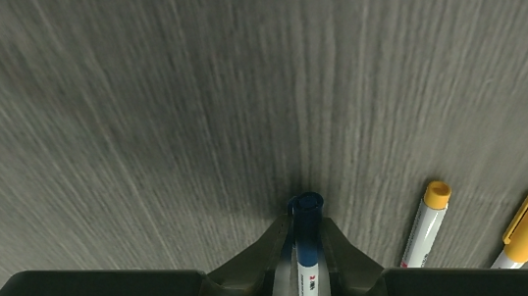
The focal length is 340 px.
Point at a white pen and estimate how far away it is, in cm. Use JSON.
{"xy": [436, 193], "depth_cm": 13.0}
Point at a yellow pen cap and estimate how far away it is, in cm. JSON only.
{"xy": [524, 246], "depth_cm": 14.9}
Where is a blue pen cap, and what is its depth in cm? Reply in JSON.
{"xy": [305, 245], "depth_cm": 14.4}
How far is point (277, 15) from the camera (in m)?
0.10
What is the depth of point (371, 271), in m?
0.09
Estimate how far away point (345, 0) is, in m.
0.09
